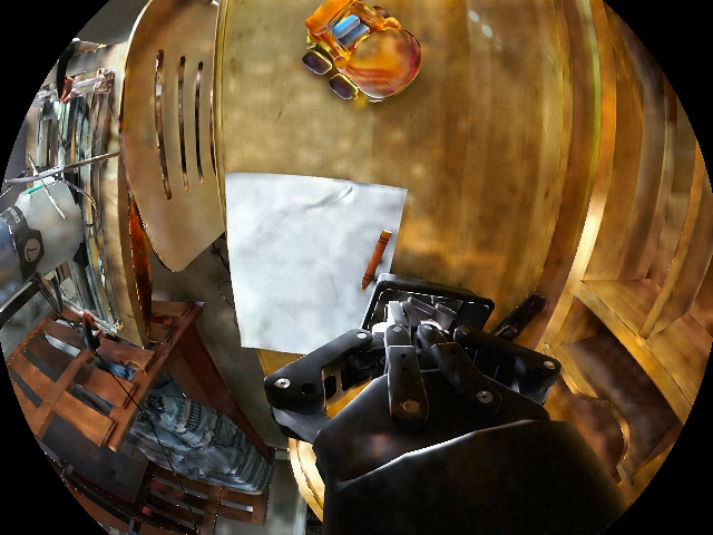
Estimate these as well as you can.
The white paper sheet @ x=274, y=256 is how far from the camera?
[a] 7 inches
[b] 12 inches
Answer: b
Where along the depth axis is the orange stick @ x=377, y=258, counting from the camera?
[a] 2 inches
[b] 7 inches
[c] 4 inches
[d] 12 inches
Answer: d
I need the depth offset of the spot at x=375, y=185 relative to the orange toy car @ x=386, y=59, please.
[a] 2 inches
[b] 4 inches
Answer: b
Tell me how far into the scene the spot at x=430, y=386 sits, measured from the camera. No need to be exact.
Answer: 3 inches
